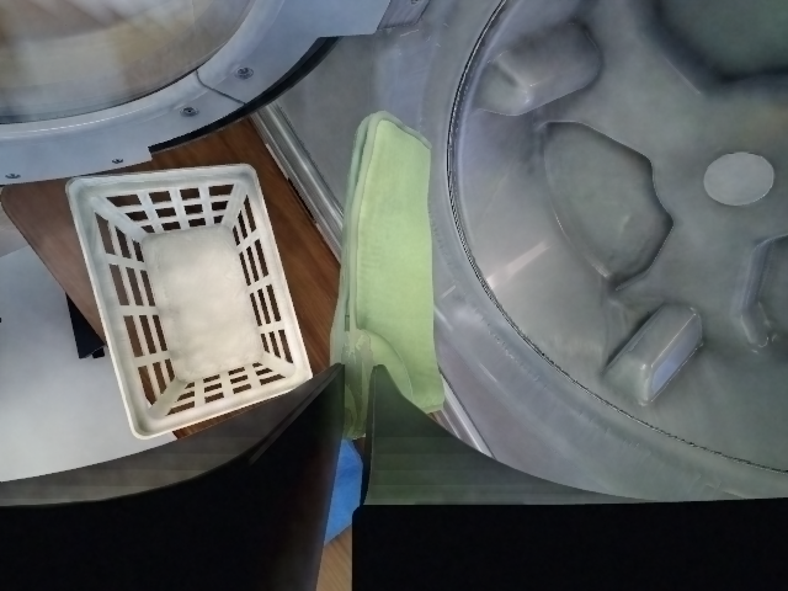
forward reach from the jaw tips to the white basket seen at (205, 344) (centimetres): 11.5
